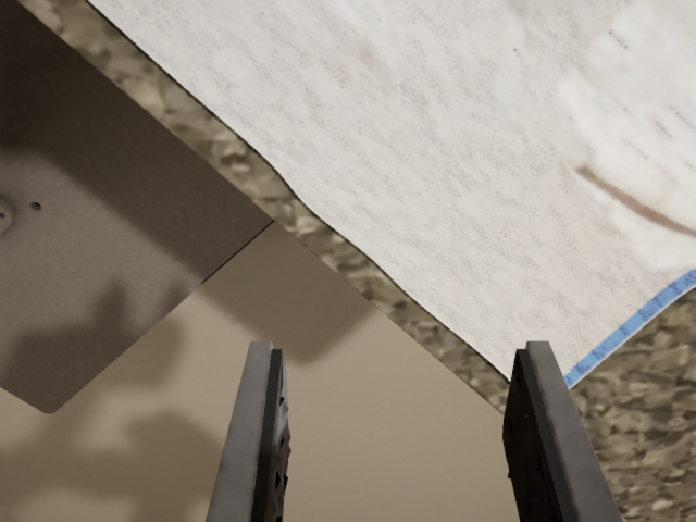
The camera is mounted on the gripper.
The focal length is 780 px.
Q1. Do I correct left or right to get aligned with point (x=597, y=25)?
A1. right

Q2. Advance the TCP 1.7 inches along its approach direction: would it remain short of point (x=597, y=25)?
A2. yes

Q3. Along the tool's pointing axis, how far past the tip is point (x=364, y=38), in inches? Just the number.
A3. 3.9

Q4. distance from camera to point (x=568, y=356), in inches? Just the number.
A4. 10.9

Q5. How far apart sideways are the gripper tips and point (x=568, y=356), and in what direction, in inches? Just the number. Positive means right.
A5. 2.7

